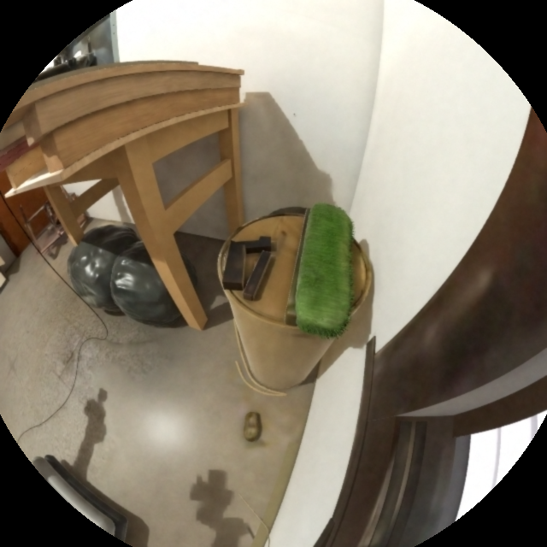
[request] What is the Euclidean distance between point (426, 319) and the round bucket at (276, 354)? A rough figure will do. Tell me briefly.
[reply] It's about 0.31 metres.
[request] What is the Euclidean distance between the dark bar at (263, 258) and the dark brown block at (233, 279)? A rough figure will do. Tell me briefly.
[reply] It's about 0.07 metres.
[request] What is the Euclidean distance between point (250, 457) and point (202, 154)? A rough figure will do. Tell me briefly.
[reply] It's about 1.32 metres.
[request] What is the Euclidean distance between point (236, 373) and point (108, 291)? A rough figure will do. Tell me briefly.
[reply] It's about 0.67 metres.
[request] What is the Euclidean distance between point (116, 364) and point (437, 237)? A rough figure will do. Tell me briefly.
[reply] It's about 1.16 metres.
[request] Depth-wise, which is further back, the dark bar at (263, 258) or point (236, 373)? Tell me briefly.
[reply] Point (236, 373) is further.
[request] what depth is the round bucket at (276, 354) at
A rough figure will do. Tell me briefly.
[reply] The camera is 0.41 metres from the round bucket at (276, 354).
